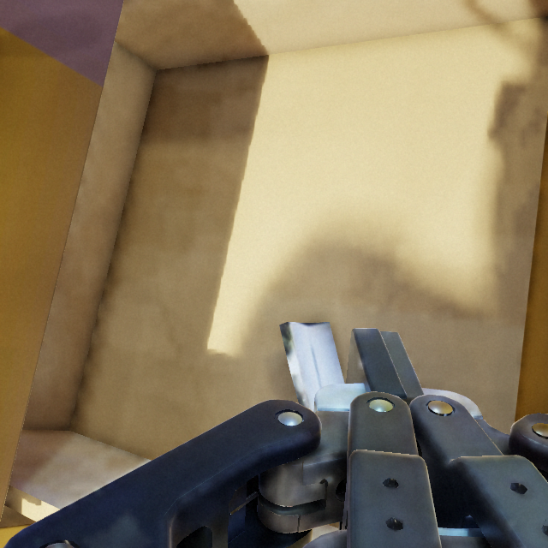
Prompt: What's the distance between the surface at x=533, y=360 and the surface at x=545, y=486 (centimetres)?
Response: 9.4 cm

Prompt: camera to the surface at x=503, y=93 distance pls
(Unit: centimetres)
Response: 37.2 cm

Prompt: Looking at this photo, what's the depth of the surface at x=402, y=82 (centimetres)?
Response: 41.1 cm

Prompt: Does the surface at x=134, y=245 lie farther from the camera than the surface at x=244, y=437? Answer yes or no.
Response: yes

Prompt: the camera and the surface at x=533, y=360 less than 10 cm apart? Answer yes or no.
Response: no

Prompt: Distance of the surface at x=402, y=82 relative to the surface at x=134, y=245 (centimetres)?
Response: 24.2 cm

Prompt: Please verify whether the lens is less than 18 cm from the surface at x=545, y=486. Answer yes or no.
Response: yes

